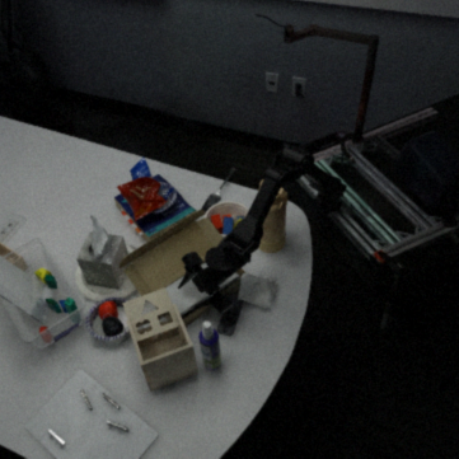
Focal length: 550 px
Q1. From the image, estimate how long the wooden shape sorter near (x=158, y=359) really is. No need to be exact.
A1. about 24 centimetres

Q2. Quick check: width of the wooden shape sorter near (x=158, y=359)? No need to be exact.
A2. about 14 centimetres

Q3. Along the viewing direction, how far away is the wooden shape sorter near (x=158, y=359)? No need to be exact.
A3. about 136 centimetres

